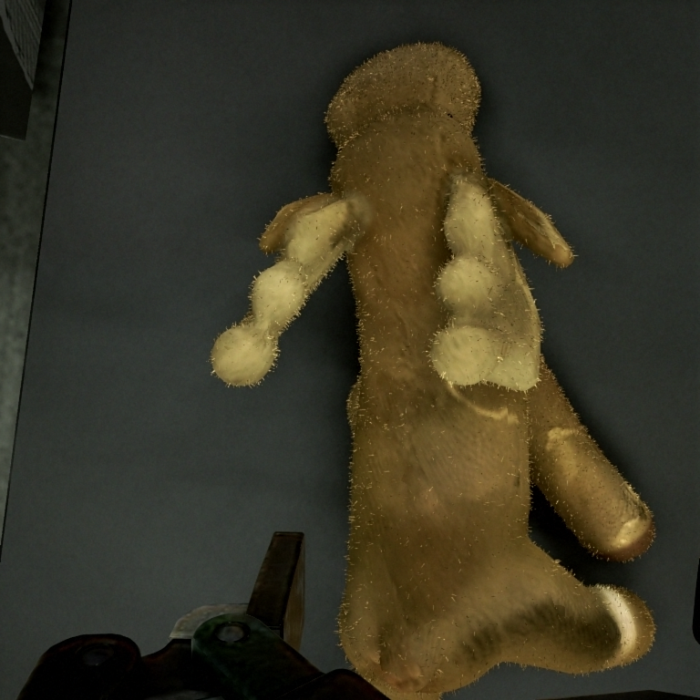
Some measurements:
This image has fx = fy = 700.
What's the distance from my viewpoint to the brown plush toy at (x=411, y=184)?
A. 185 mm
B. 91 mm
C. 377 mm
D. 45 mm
A
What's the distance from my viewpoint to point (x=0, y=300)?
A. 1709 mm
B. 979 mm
B
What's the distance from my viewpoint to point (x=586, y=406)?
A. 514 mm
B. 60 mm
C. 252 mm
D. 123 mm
C
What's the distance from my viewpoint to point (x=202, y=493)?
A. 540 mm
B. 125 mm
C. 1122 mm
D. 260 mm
D
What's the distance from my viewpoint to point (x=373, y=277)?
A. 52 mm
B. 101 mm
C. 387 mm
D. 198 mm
D
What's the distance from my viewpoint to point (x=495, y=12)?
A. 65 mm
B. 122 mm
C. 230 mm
C
